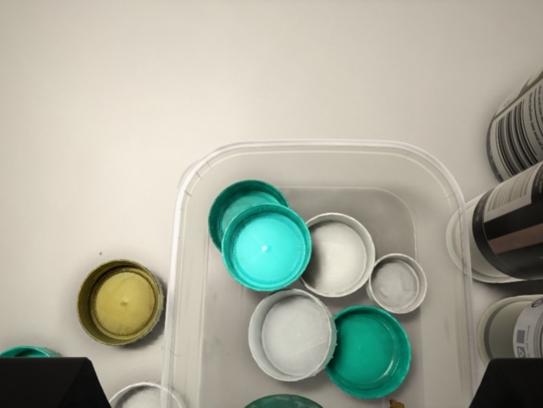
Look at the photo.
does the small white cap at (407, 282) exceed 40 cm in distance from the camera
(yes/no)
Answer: No.
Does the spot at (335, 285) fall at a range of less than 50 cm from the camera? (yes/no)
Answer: Yes.
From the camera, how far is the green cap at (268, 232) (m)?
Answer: The green cap at (268, 232) sits about 0.218 m away.
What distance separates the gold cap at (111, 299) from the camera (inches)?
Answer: 8.9 in from the camera.
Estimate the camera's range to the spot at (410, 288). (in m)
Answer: 0.223 m.
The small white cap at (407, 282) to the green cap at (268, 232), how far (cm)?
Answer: I'd say 7.3 cm.
